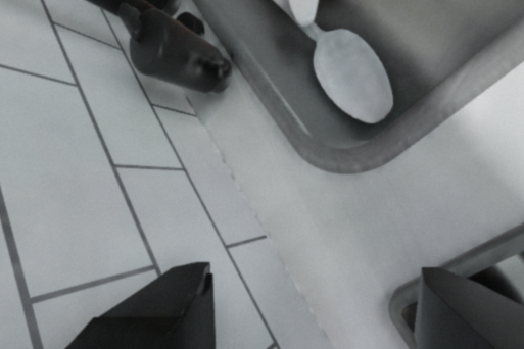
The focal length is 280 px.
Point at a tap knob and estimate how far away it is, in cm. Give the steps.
Location: (167, 52)
Opposite edges: (158, 80), (176, 21)
Span in pixels = sqrt((176 - 158)^2 + (80 - 21)^2) = 62 px
Physical span: about 3.0 cm
Distance from the camera = focal length * physical span / span in pixels = 280 * 3.0 / 62 = 13.5 cm
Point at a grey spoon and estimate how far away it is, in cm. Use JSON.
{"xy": [352, 81], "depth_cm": 17.9}
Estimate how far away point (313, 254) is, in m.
0.149
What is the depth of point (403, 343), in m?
0.127
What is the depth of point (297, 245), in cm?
15.4
